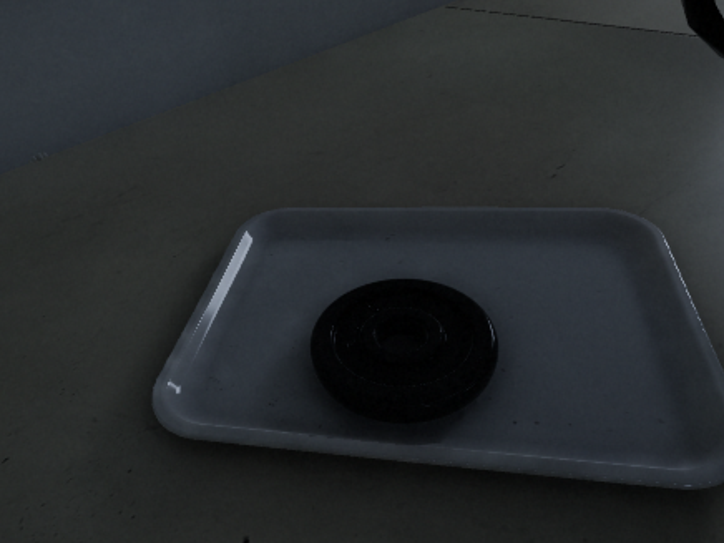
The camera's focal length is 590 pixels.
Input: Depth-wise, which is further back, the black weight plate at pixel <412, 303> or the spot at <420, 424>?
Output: The black weight plate at pixel <412, 303> is more distant.
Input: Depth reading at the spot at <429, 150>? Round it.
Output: About 50 cm.
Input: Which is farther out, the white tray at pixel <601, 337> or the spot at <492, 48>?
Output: Looks like the spot at <492, 48>.
